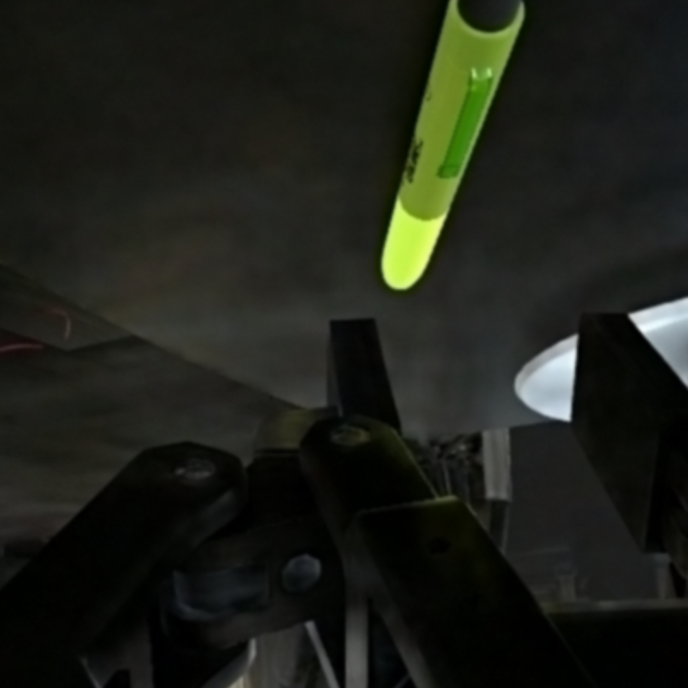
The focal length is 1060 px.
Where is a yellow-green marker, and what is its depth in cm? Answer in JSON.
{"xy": [432, 177], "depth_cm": 22.3}
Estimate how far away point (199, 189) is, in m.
0.25
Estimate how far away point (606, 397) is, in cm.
15.8
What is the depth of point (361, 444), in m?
0.12
